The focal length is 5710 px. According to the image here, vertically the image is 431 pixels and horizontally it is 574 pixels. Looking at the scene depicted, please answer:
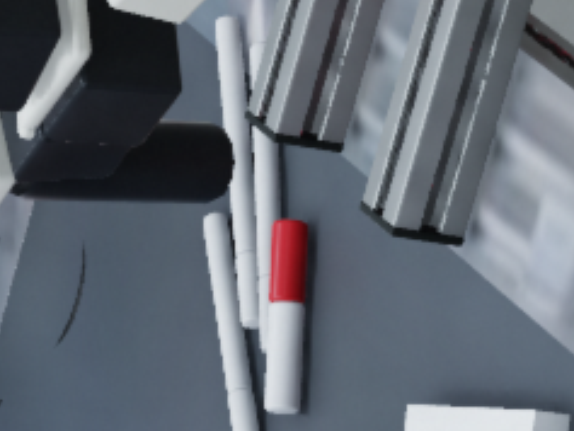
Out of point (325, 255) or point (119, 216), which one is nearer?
point (325, 255)

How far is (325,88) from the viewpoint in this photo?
2.162 m

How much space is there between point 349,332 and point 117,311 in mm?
208

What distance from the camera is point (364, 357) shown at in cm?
212.6

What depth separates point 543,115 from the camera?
2.028m

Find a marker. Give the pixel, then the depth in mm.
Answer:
(291, 340), 2163 mm

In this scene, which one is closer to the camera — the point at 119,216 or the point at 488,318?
the point at 488,318

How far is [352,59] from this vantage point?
7.063 feet

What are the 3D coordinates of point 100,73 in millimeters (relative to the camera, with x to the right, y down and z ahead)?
(-50, -38, 1516)

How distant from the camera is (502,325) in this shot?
2.035m

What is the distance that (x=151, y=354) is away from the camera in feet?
7.517

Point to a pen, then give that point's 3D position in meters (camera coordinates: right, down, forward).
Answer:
(245, 403), at (-0.016, 0.072, 2.194)

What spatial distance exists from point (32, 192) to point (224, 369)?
25.81 inches

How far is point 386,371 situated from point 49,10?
24.65 inches

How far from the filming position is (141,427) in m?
2.290

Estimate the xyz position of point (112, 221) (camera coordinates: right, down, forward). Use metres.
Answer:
(-0.072, 0.002, 2.341)

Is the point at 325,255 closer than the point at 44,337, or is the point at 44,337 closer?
the point at 325,255

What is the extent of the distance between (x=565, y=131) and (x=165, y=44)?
0.504m

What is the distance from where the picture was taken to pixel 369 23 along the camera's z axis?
2.150 m
